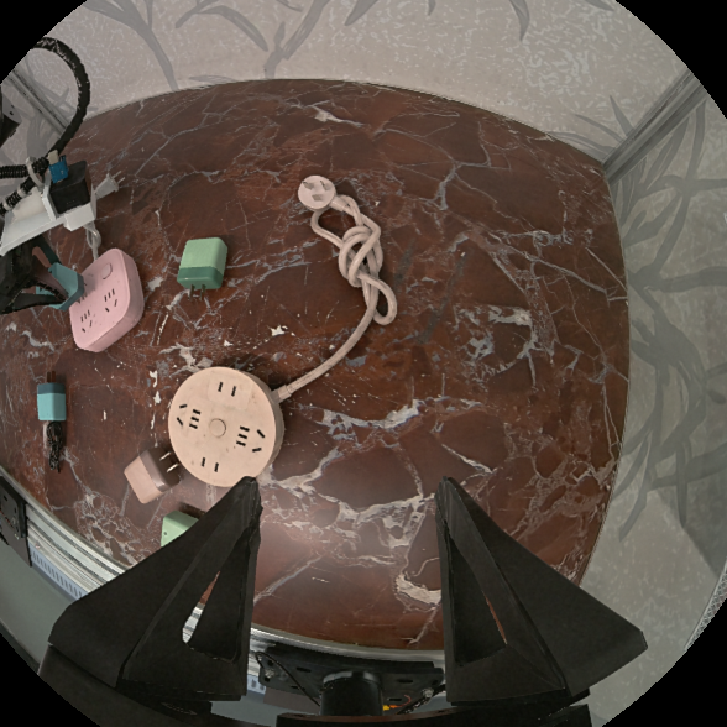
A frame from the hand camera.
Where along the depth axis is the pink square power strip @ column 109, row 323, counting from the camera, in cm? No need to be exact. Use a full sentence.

The pink square power strip @ column 109, row 323 appears at a camera distance of 23 cm.

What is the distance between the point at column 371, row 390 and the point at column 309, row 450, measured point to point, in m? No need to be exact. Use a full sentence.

A straight line from the point at column 371, row 390 to the point at column 309, row 450 would be 0.08 m long.

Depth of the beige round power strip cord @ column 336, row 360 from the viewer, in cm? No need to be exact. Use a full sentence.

The beige round power strip cord @ column 336, row 360 is at a depth of 25 cm.

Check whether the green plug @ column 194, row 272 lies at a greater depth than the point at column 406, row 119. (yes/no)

No.

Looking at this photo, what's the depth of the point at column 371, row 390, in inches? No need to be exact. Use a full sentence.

The camera sees the point at column 371, row 390 at a depth of 10 in.

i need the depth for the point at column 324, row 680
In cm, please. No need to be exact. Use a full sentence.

In this image, the depth of the point at column 324, row 680 is roughly 19 cm.

